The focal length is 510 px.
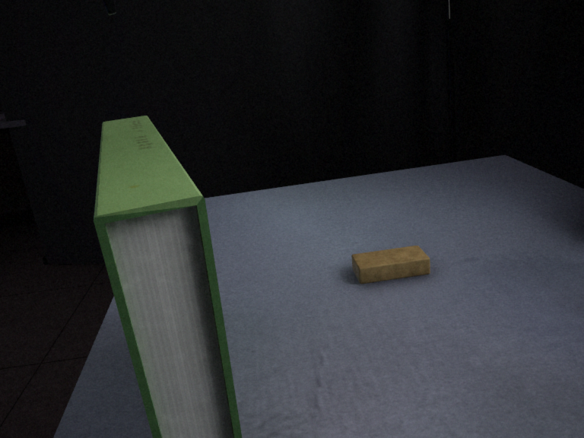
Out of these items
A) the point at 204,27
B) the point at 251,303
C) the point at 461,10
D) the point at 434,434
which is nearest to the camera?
the point at 434,434

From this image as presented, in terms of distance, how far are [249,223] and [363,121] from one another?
149.6 centimetres

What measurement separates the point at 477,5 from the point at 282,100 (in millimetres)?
781

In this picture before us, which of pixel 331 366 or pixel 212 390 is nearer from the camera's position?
pixel 212 390

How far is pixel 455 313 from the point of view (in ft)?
1.196

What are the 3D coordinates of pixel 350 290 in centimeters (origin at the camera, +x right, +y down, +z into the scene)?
(4.8, 5.8, 41.5)

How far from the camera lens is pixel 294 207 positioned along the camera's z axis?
2.077 feet

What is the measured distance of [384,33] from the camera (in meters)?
1.872

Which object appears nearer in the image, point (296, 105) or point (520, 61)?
point (520, 61)

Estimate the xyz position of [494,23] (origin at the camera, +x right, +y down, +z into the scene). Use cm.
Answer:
(70.9, -68.2, 178.3)

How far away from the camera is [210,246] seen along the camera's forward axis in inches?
5.95

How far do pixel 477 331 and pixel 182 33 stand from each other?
1.949 metres

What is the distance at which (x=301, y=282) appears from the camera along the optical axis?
437mm

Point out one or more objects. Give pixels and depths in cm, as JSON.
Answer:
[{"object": "wooden block", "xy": [368, 266], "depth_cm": 41.7}]

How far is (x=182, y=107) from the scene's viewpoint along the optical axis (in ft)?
6.990

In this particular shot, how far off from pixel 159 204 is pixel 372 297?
0.283m

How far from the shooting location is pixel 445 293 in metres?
0.394

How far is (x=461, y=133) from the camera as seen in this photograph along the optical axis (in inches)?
76.44
